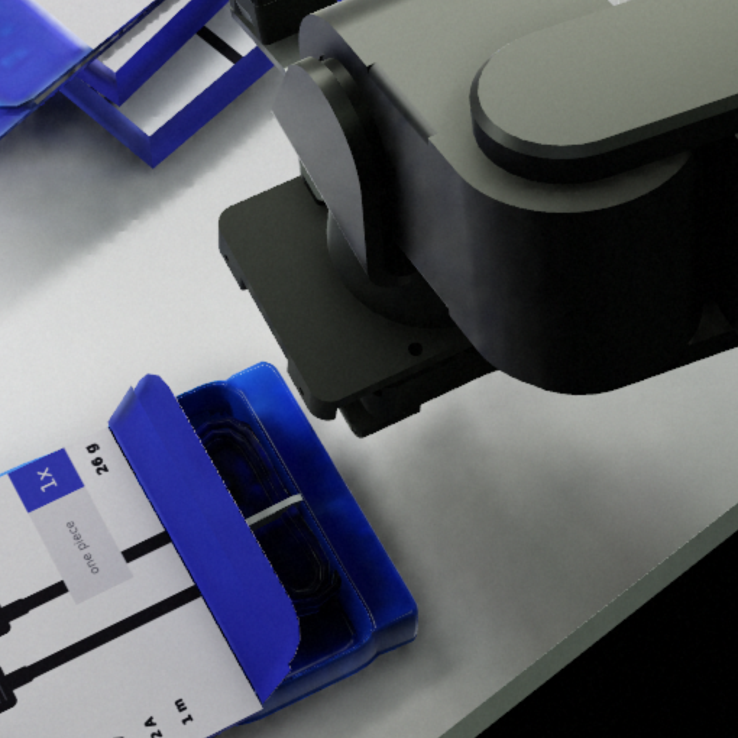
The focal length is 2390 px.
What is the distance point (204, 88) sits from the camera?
0.78m

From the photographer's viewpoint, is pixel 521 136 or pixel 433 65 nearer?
pixel 521 136

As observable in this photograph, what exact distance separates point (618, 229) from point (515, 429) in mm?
242

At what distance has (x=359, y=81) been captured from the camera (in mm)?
558

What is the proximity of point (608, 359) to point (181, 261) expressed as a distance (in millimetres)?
263

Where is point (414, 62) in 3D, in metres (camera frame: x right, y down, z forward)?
(0.010, -0.070, 0.547)

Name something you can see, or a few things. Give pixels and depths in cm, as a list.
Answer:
- white box (201, 60): 78.9 cm

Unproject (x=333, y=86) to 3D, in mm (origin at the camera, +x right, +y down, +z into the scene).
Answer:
(-8, -66, 559)

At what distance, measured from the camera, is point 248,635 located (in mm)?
684

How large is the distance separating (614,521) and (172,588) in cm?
13.9

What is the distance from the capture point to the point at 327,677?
0.70 m

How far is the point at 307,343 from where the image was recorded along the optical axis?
0.64m

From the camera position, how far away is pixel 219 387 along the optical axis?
0.74m

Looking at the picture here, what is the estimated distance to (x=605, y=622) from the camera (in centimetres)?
74.0

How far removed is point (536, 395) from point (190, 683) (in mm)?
150

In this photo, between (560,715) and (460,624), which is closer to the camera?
(460,624)

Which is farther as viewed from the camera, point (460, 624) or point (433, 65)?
point (460, 624)

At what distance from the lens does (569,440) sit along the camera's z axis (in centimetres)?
74.9
